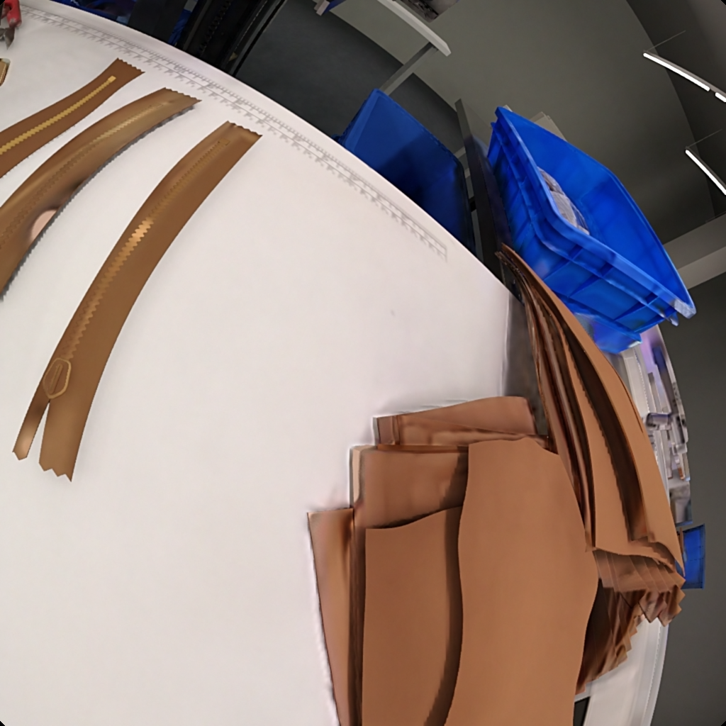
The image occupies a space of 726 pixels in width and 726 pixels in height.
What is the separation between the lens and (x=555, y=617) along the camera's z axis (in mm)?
124

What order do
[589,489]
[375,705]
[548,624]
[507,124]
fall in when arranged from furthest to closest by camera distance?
[507,124] > [589,489] > [548,624] > [375,705]

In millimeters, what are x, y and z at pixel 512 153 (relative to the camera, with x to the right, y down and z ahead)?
(292, -410, 559)

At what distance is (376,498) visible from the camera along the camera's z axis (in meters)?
0.14

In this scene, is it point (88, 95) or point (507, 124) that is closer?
point (88, 95)

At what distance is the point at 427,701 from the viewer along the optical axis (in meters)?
0.10

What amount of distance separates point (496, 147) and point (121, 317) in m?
0.82

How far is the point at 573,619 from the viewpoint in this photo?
0.419ft

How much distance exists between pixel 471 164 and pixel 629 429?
0.70m

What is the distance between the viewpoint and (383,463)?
15.1 centimetres

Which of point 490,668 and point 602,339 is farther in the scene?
point 602,339

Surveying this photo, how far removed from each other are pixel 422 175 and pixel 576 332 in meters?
0.94

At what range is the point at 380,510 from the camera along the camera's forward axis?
142 millimetres

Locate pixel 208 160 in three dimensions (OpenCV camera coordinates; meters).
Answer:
(-0.081, -0.106, 0.150)

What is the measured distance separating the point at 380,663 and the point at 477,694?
4.6cm

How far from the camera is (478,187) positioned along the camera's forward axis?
24.79 inches

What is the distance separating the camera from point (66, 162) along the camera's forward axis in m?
0.10
